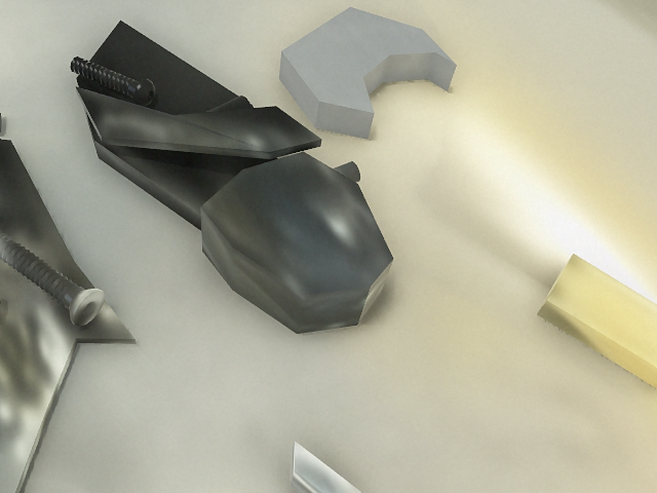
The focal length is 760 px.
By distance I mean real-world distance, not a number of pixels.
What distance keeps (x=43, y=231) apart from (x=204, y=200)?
4.2 centimetres

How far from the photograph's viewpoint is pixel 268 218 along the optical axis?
0.185 meters

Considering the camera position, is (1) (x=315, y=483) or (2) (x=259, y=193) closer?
(1) (x=315, y=483)

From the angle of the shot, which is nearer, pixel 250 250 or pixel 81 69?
pixel 250 250

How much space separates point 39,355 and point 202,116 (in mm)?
73

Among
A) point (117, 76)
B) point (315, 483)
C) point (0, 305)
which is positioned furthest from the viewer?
point (117, 76)

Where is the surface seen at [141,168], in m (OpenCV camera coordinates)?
(-0.051, -0.021, 0.205)

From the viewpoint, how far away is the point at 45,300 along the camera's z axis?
18.6 centimetres

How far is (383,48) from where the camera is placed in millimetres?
235

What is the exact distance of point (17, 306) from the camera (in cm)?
18.5

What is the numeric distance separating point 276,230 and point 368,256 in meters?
0.023

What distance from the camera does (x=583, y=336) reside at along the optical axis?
0.653 feet

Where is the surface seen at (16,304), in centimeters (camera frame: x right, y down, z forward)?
(-7.6, 1.4, 18.5)

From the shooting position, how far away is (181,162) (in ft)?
0.680

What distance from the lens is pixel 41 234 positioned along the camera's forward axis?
0.196 meters

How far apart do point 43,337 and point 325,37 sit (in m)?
0.122

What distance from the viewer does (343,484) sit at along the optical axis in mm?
161
